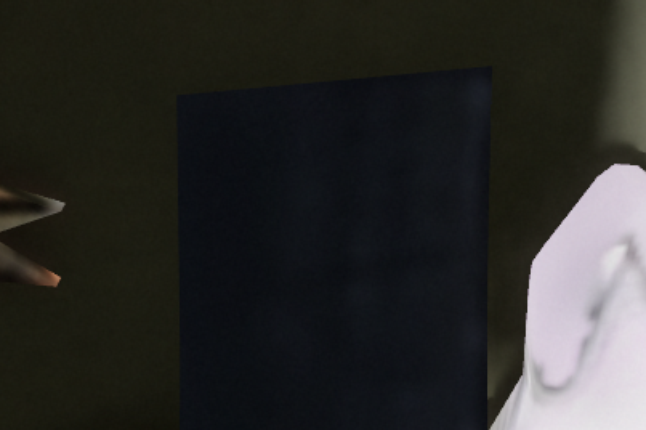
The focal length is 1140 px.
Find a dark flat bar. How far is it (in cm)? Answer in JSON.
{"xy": [393, 296], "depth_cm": 9.6}
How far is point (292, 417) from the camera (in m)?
0.097
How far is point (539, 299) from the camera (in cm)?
15.6
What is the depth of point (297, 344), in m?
0.096
